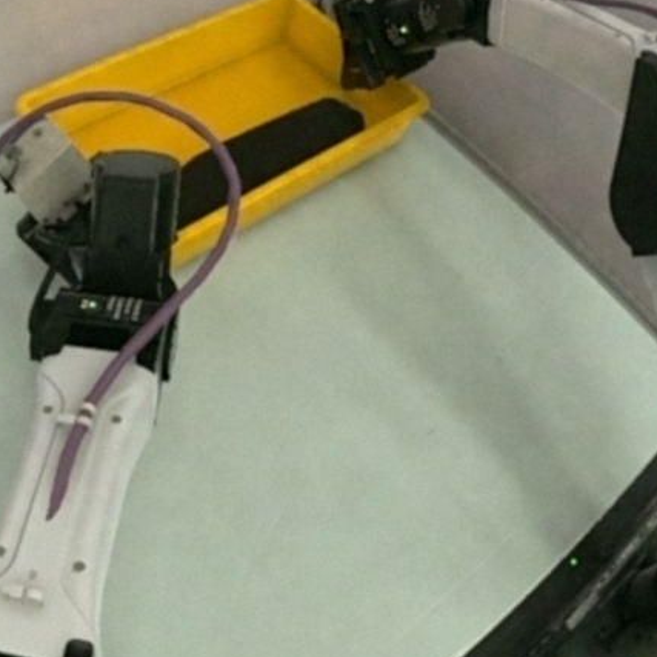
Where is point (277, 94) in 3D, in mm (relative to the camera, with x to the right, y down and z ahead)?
(-55, -270, 840)

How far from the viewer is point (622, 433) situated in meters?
0.692

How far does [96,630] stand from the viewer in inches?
11.09

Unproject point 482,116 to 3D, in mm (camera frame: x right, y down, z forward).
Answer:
(196, -255, 892)

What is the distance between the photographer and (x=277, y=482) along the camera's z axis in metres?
0.611

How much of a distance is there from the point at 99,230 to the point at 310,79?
0.507 meters

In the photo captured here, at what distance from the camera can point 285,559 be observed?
0.579m

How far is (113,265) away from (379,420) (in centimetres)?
30.1

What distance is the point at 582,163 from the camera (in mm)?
812

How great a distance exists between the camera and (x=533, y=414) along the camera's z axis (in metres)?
0.686

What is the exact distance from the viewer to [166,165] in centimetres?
45.5

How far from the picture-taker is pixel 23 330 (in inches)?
24.99

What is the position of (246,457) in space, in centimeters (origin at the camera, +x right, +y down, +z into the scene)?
(-6.6, 10.8, 61.7)

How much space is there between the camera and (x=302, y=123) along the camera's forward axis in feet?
2.431

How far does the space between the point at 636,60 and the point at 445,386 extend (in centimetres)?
34.7
